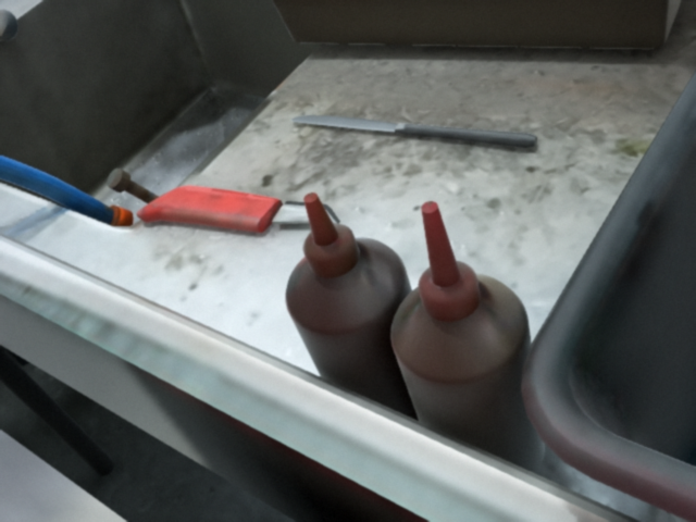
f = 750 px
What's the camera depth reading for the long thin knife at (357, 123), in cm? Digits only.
64.5

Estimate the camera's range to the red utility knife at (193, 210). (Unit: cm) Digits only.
60.5

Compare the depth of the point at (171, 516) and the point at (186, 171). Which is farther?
point at (171, 516)

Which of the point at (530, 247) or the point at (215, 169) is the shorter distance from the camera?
point at (530, 247)

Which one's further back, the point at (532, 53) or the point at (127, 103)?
point at (127, 103)

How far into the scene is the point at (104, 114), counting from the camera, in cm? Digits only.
114.7

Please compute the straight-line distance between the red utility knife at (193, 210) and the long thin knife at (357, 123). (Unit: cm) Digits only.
15.9

